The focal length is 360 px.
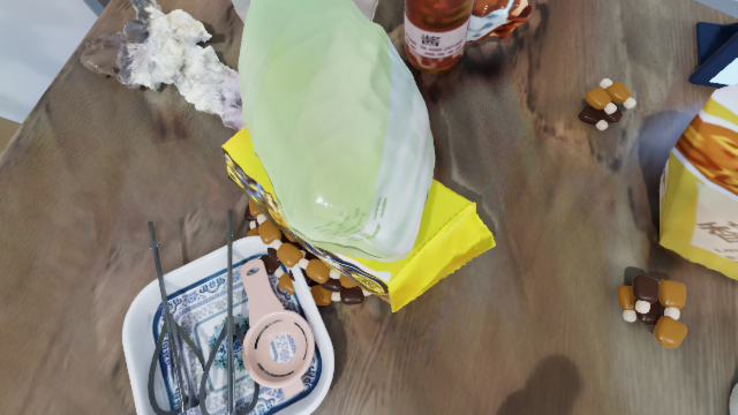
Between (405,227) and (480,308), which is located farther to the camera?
(480,308)

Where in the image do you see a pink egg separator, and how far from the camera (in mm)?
(263, 292), 298 mm

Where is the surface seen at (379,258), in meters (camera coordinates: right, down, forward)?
(0.006, 0.030, 0.212)

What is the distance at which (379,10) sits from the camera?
43.0 centimetres

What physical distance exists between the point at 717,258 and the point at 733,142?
11.2 cm

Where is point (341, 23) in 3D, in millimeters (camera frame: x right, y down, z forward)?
(-17, -116, 225)

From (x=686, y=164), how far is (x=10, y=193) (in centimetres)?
60.7

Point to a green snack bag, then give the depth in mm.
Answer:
(377, 168), 198 mm

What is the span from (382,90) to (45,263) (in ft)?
1.18

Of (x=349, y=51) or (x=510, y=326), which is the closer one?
(x=349, y=51)

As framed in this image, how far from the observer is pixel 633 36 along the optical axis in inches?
15.34

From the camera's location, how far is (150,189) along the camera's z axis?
1.186 ft

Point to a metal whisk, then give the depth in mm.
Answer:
(170, 327), 285 mm

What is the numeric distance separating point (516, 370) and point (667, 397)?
10.9 cm

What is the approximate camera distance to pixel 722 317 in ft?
0.93

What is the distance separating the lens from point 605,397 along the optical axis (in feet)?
0.88

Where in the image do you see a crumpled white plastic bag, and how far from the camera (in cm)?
(163,40), 39.8 cm

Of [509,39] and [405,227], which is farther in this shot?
[509,39]

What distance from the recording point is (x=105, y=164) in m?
0.38

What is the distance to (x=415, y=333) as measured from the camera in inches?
11.58

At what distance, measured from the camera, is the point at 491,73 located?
385mm
